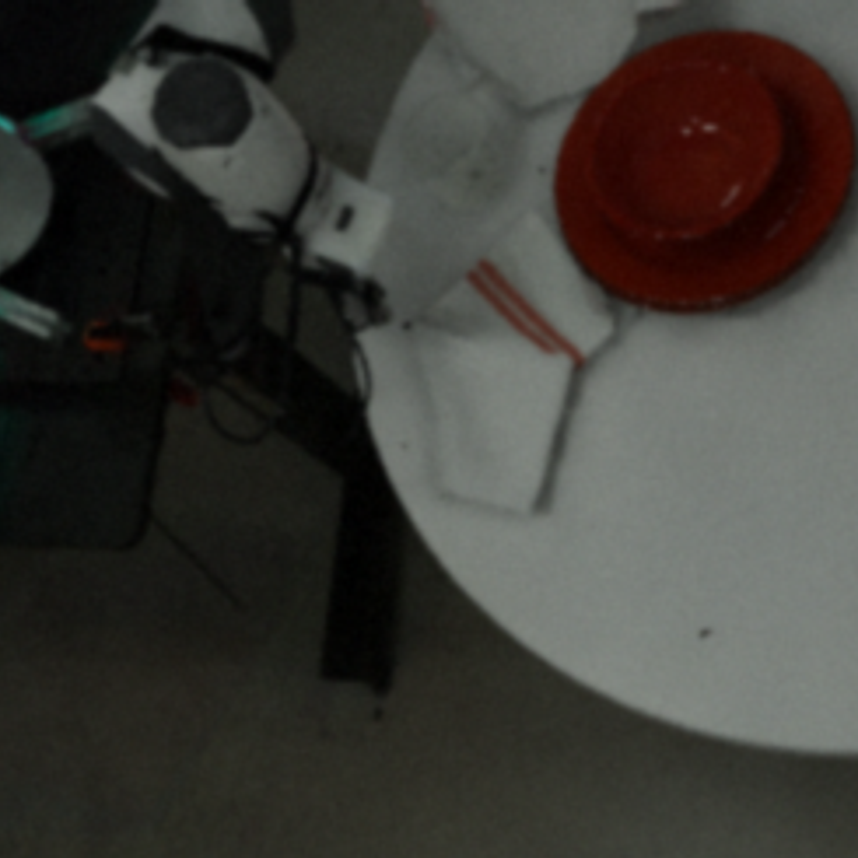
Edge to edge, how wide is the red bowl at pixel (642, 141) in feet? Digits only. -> 0.5
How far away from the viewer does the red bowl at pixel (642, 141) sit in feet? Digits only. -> 4.6
